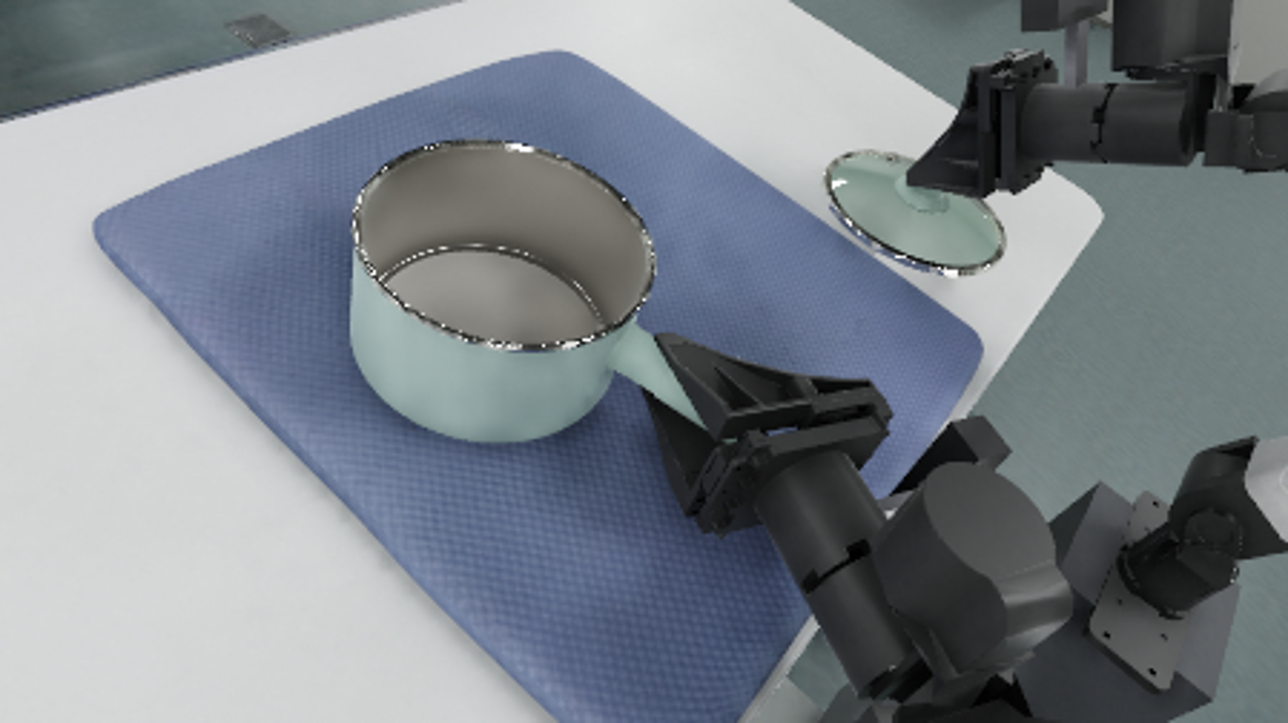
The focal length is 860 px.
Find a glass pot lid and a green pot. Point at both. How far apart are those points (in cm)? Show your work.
Glass pot lid: at (867, 196), depth ≈ 73.2 cm
Green pot: at (486, 259), depth ≈ 58.6 cm
Difference in the image plane ≈ 30.6 cm
Depth difference = 73.2 − 58.6 = 14.6 cm
Straight-line distance = √(difference in the image plane² + depth difference²) = √(30.6² + 14.6²) = 33.9 cm
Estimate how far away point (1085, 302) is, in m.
2.181
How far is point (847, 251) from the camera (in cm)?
71.6
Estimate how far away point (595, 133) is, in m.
0.728
